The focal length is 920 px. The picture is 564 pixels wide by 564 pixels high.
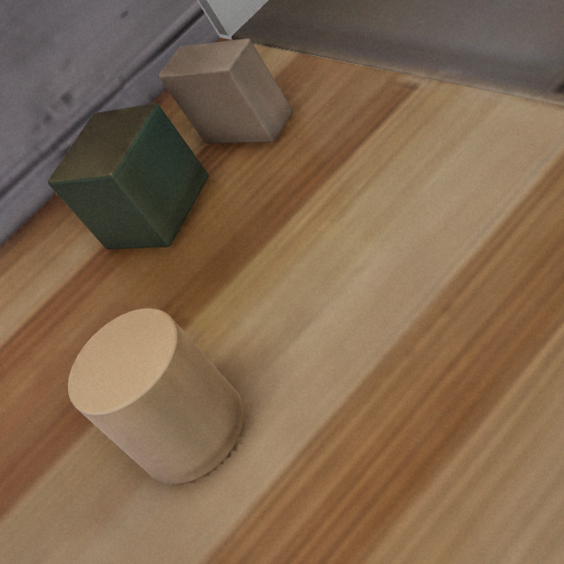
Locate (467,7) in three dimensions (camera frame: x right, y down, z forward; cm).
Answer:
(5.7, -8.4, 28.3)

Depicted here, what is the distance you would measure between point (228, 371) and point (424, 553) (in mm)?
75

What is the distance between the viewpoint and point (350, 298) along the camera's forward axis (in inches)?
8.81

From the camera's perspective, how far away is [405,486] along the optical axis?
18.2cm

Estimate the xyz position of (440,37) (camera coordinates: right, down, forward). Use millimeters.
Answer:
(48, -74, 280)

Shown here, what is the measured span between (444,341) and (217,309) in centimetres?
6.8

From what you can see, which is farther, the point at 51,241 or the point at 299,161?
the point at 51,241

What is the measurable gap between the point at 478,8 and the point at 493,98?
0.047 meters

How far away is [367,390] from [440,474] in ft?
0.095

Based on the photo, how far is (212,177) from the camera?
0.287 m

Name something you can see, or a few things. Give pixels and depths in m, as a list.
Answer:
- small rectangular block (207, 87): 0.276 m
- beige cylinder (158, 381): 0.191 m
- green block (116, 168): 0.255 m

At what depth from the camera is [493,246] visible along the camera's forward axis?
21.3 cm

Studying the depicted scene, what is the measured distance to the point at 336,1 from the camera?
1.066 feet

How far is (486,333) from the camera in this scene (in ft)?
0.647

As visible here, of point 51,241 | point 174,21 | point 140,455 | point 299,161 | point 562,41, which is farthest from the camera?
point 174,21

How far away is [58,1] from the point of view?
30.7 centimetres

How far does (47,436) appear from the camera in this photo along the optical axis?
0.799 ft

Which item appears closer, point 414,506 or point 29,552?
point 414,506
